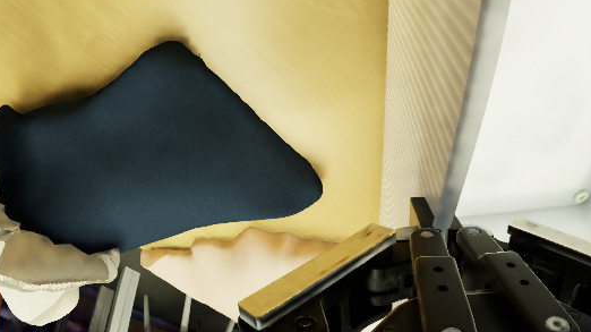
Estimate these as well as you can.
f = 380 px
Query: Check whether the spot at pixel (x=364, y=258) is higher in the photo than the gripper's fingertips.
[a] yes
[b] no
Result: b
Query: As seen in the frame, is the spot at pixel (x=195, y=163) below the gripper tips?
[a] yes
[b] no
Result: b
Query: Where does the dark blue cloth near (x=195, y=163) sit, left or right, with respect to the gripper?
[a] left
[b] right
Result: a
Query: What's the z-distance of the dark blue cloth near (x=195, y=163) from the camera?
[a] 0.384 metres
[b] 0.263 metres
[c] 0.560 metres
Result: b
